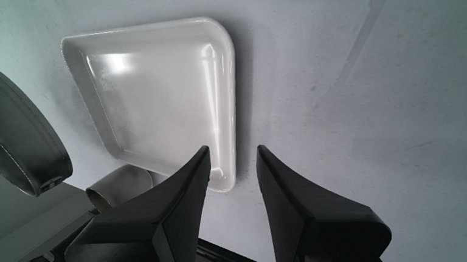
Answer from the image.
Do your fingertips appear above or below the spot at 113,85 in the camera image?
below
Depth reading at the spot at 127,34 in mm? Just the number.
154
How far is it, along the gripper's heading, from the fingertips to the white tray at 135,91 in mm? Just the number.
113
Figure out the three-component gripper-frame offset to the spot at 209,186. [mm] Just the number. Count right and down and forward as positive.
[-32, 91, 57]
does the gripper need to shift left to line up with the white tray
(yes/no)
yes
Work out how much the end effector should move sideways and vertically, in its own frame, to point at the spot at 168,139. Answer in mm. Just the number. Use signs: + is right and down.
[-94, 39]
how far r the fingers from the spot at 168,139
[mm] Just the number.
141
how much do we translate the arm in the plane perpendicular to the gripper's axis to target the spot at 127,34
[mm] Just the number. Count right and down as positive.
[-109, -90]
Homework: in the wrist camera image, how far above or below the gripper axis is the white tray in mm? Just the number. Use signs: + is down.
-28
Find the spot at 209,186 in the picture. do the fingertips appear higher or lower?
higher
